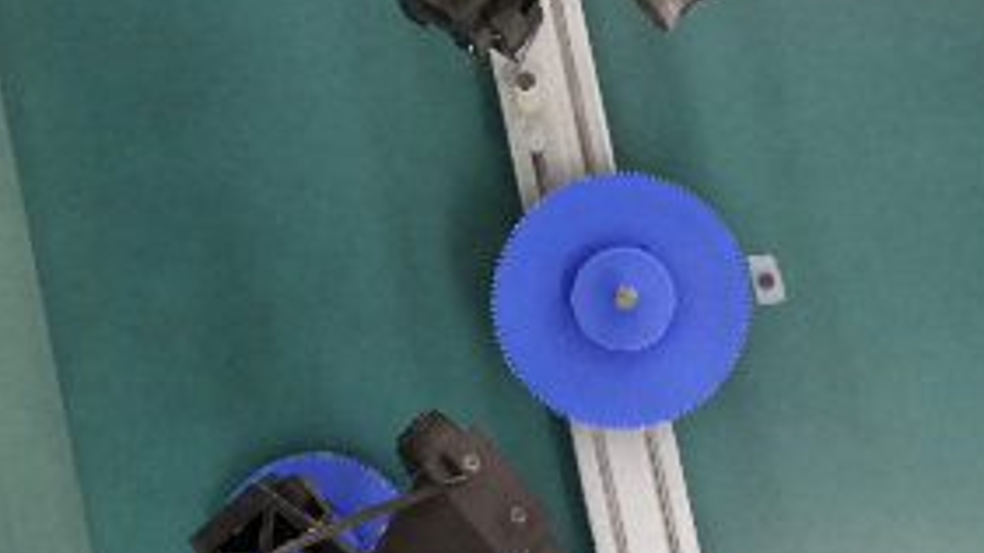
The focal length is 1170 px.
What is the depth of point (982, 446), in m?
0.739
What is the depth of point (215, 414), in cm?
71.9
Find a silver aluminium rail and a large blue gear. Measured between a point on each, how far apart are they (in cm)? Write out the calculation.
Silver aluminium rail: at (646, 470), depth ~ 69.8 cm
Large blue gear: at (695, 274), depth ~ 68.7 cm
Difference in the image plane ~ 12.0 cm
Depth difference = 69.8 - 68.7 = 1.1 cm
Straight-line distance = sqrt(difference in the image plane**2 + depth difference**2) = sqrt(12.0**2 + 1.1**2) = 12.1 cm
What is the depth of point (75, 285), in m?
0.721
